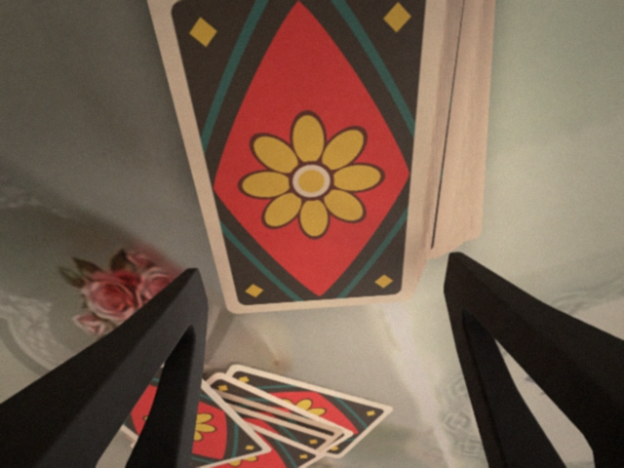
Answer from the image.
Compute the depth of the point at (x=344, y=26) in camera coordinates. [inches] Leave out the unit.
3.3
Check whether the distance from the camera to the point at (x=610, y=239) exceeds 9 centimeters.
yes
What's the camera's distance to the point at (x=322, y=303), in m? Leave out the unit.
0.128
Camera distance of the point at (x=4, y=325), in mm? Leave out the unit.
173
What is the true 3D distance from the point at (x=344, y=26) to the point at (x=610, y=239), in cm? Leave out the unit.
13.2
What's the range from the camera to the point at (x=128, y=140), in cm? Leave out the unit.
12.8
